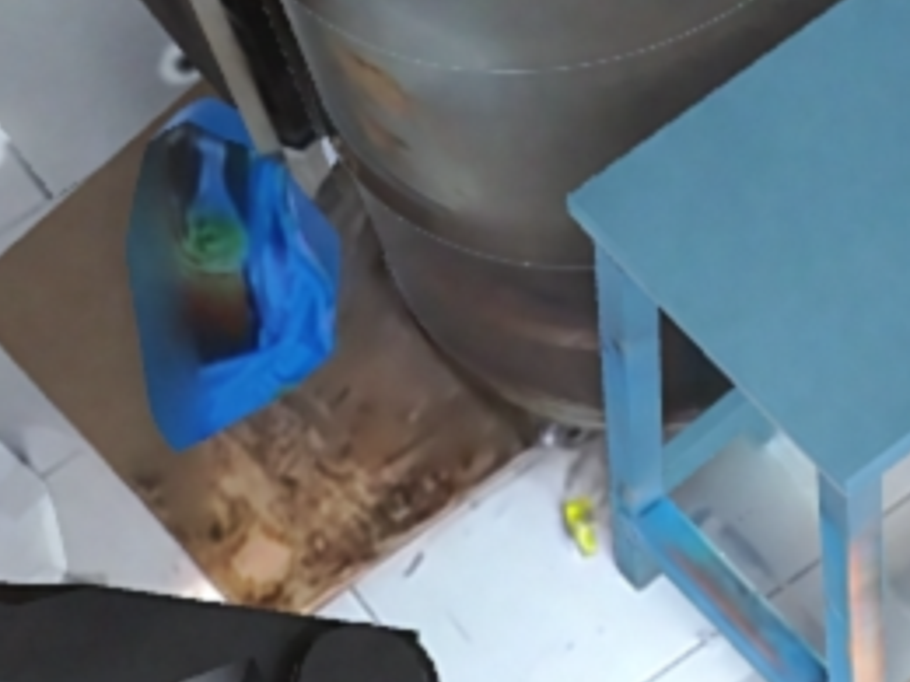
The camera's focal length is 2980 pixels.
true width of the blue carrier bag near x=232, y=334 (m):
0.23
estimated depth of the blue carrier bag near x=232, y=334 (m):
3.06
